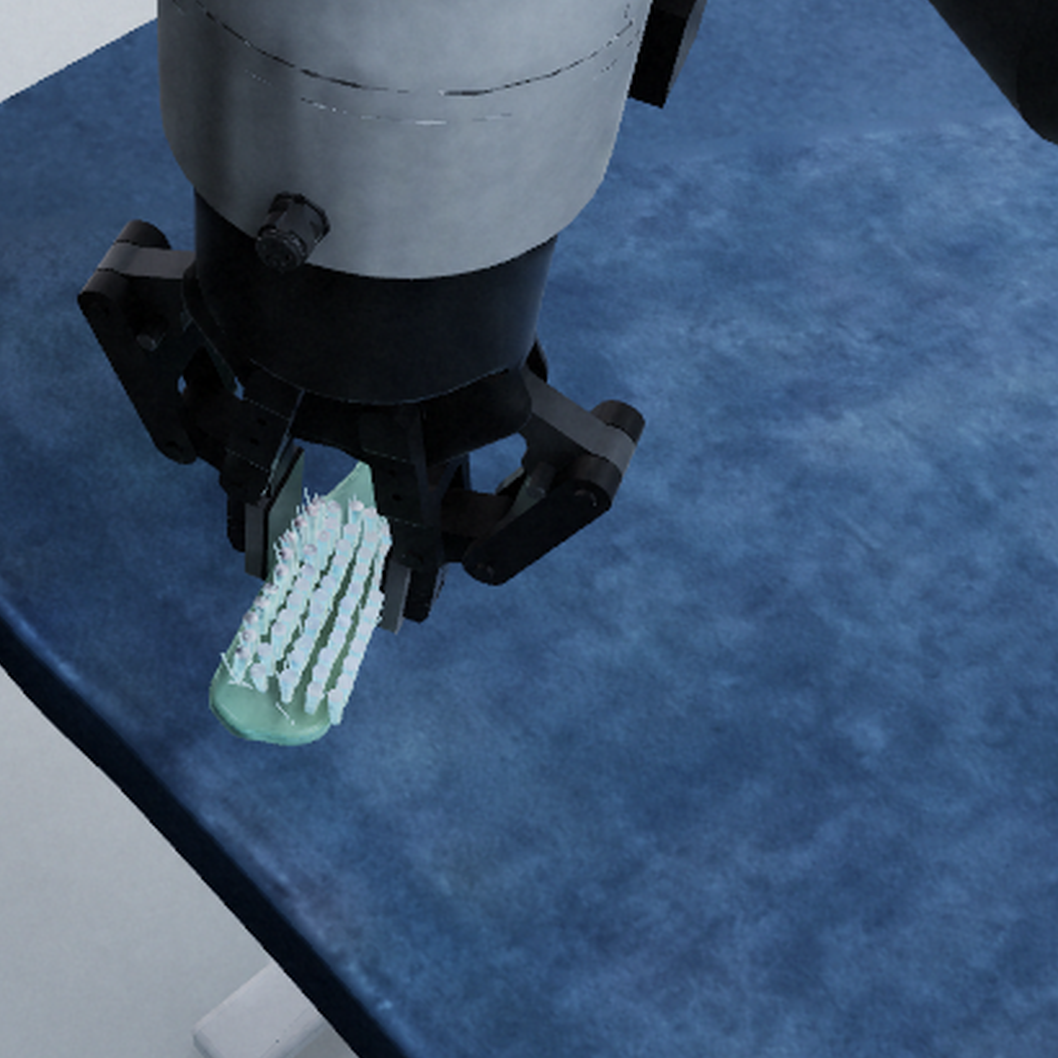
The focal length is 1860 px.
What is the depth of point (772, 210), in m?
0.68
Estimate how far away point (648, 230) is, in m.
0.67
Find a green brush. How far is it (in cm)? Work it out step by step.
Location: (300, 648)
Endpoints: (263, 585), (374, 629)
Apparent size = sqrt((374 - 263)**2 + (629 - 585)**2) = 119 px
Real size ~ 3.2 cm
Depth = focal length * real size / apparent size = 1860 * 3.2 / 119 = 50.0 cm
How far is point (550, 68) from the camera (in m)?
0.30
